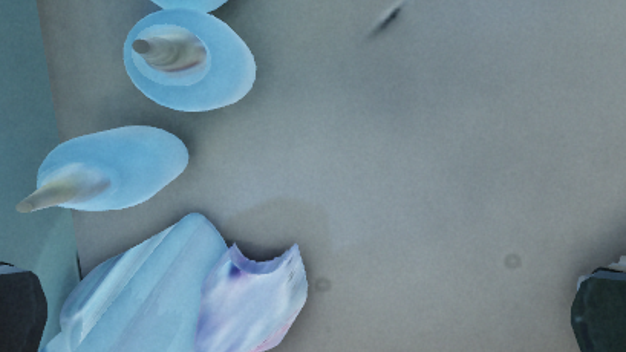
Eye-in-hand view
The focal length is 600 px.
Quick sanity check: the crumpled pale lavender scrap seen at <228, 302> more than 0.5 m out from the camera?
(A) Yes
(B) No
B
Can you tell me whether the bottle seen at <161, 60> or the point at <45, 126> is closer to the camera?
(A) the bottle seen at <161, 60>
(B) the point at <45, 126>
A
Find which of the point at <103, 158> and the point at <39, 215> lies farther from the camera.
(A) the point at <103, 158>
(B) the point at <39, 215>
B
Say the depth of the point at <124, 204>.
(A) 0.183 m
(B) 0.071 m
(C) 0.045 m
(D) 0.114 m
A
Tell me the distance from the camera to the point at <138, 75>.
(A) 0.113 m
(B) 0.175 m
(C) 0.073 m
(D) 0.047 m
B
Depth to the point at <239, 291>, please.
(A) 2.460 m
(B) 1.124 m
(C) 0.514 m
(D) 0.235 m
D
